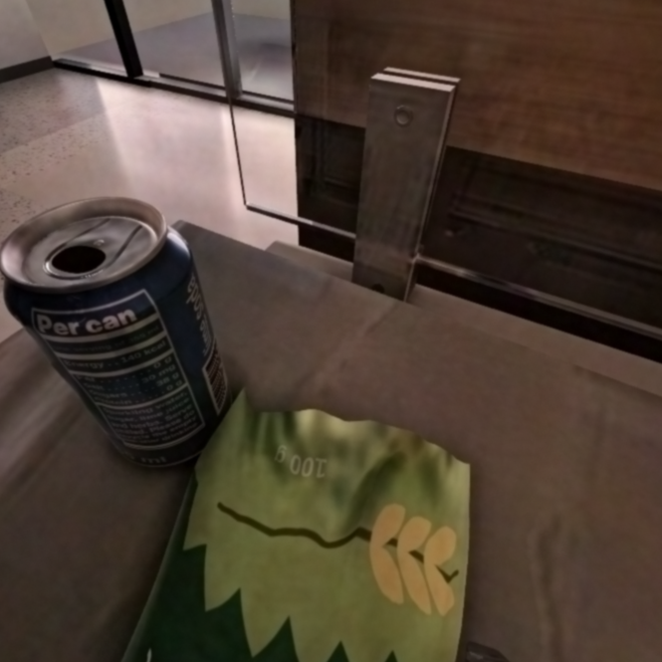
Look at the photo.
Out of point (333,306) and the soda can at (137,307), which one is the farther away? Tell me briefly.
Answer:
For point (333,306) versus the soda can at (137,307), the deeper object is point (333,306).
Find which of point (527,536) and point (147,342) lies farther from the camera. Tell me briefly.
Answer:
When point (527,536) and point (147,342) are compared by camera distance, the farther is point (527,536).
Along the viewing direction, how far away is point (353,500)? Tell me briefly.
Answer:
In this image, the depth of point (353,500) is roughly 5.2 inches.
